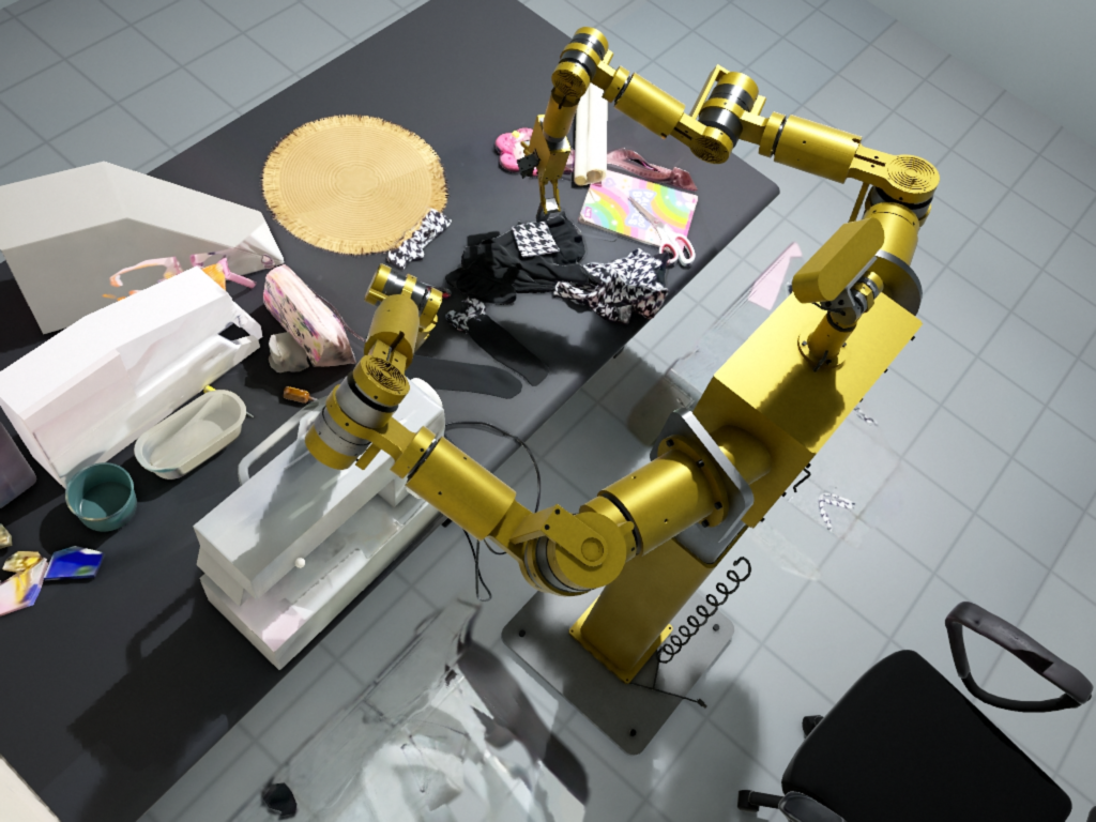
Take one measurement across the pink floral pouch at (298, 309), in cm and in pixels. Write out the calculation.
True size ≈ 21.4 cm
Endpoints: (268, 272), (343, 364)
Size in pixels = √((343 − 268)² + (364 − 272)²) = 119 px
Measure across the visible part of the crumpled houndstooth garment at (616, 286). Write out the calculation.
True size ≈ 23.1 cm
Endpoints: (555, 286), (664, 286)
Size in pixels = 664 − 555 = 109 px
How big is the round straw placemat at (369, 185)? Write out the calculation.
True size ≈ 39.0 cm
Endpoints: (259, 185), (446, 185)
Size in pixels = 446 − 259 = 187 px
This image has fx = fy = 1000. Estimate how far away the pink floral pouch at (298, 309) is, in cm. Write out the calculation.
Distance from the camera = focal length × true size ÷ size in pixels = 1000 × 21.4 ÷ 119 = 179.8 cm
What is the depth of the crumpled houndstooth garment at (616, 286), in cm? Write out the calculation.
Distance from the camera = focal length × true size ÷ size in pixels = 1000 × 23.1 ÷ 109 = 211.9 cm
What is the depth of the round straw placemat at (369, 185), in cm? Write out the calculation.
Distance from the camera = focal length × true size ÷ size in pixels = 1000 × 39.0 ÷ 187 = 208.6 cm
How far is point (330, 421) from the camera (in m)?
1.286
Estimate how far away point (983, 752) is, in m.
2.026
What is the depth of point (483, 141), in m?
2.231
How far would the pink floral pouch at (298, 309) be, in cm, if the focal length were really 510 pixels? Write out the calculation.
Distance from the camera = focal length × true size ÷ size in pixels = 510 × 21.4 ÷ 119 = 91.7 cm
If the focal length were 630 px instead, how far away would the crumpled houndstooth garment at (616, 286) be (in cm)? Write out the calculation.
Distance from the camera = focal length × true size ÷ size in pixels = 630 × 23.1 ÷ 109 = 133.5 cm
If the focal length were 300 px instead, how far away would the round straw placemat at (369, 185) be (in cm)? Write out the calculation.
Distance from the camera = focal length × true size ÷ size in pixels = 300 × 39.0 ÷ 187 = 62.6 cm
